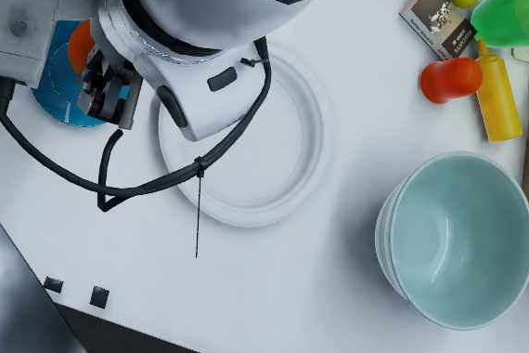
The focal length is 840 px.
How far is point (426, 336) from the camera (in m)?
0.87
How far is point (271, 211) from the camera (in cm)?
79.4
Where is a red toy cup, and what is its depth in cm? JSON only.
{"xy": [449, 85], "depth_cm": 84.9}
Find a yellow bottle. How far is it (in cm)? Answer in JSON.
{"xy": [504, 126], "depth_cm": 88.7}
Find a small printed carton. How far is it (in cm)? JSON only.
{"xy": [445, 32], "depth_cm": 88.1}
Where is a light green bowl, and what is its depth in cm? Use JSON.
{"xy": [428, 228], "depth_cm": 86.6}
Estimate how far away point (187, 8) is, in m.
0.42
